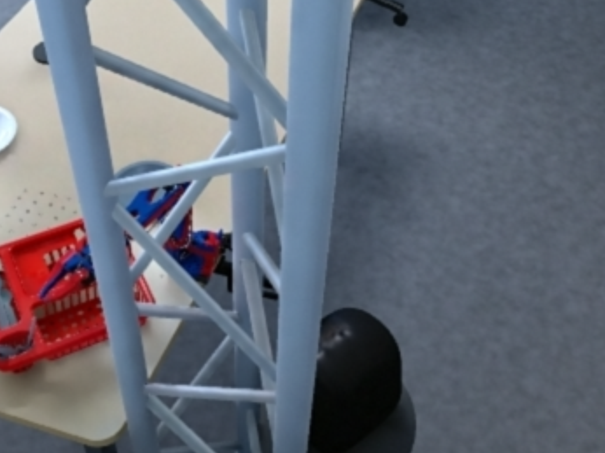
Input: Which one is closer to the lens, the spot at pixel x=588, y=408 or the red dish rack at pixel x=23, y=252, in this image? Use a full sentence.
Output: The spot at pixel x=588, y=408 and the red dish rack at pixel x=23, y=252 differ in depth, and the closer of them is the red dish rack at pixel x=23, y=252.
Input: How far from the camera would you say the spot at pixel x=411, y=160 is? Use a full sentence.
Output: The distance between the lens and the spot at pixel x=411, y=160 is 3.06 meters.
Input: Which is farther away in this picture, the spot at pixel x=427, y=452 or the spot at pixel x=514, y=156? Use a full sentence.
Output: In terms of distance to the camera, between the spot at pixel x=427, y=452 and the spot at pixel x=514, y=156 the larger belongs to the spot at pixel x=514, y=156.
